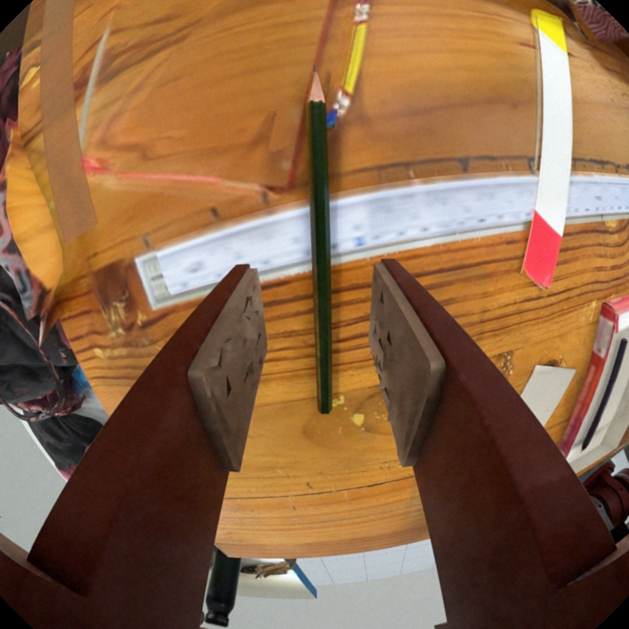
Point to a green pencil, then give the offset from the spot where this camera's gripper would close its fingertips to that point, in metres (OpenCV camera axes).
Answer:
[322, 240], offset (0.003, -0.027, 0.039)

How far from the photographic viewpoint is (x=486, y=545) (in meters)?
0.017

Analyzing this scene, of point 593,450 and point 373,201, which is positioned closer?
point 373,201

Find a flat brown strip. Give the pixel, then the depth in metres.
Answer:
(73, 205), 0.107 metres

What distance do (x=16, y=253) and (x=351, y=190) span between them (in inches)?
6.32

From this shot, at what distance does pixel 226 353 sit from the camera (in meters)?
0.041

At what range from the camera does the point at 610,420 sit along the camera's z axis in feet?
0.568

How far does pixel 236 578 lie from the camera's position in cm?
45.4

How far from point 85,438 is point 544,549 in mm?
562

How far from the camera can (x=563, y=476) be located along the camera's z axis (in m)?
0.015

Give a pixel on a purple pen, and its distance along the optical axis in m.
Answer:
(602, 403), 0.154 m

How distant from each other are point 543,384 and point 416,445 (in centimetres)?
18.0

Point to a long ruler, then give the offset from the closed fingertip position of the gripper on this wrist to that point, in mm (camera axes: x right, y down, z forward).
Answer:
[365,212], offset (20, -40, 41)

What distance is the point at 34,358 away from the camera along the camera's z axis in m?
0.203

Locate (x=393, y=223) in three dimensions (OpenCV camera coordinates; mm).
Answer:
(33, -38, 114)

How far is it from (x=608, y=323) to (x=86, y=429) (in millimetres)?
647

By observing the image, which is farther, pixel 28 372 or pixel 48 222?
pixel 28 372

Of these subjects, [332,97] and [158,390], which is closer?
[158,390]

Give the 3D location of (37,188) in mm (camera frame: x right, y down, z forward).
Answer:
(-160, -73, 101)

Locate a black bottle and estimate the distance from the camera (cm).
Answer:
(223, 575), 44.6 cm

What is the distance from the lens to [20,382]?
0.204 m

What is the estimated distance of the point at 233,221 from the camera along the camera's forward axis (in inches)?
4.51
